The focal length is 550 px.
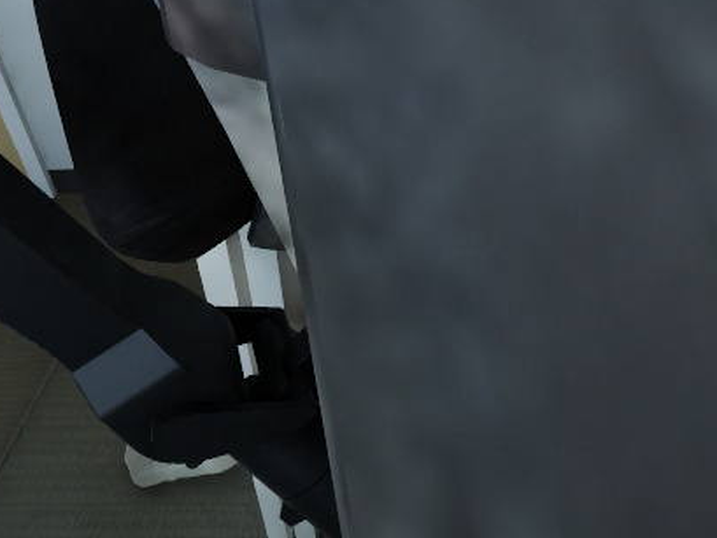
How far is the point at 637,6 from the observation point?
0.120 m

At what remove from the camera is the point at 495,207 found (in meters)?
0.102

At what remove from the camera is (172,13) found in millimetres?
159

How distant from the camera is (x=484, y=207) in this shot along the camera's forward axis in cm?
10.2

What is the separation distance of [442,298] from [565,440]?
0.102 feet

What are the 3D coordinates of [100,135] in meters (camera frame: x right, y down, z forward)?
(-0.147, -0.075, 0.313)

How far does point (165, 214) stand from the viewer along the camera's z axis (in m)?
0.374

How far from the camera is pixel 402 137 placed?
10.6 centimetres

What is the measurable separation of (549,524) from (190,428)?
0.602 feet

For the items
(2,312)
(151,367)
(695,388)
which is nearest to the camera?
(695,388)

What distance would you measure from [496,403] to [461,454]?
0.010 metres

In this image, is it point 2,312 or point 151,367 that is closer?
point 2,312

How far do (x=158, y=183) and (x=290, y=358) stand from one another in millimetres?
163

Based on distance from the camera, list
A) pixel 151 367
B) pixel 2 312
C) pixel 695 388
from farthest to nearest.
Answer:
1. pixel 151 367
2. pixel 2 312
3. pixel 695 388

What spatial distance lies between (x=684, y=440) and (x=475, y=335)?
0.039 metres

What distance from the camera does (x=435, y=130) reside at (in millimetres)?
106

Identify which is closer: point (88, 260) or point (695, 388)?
point (695, 388)

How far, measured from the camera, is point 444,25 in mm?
113

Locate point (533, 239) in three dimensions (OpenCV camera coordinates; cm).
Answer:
(3.2, -0.5, 10.1)

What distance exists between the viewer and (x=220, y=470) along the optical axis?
3.528 ft

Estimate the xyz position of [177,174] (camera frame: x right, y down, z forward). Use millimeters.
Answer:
(-123, -64, 374)
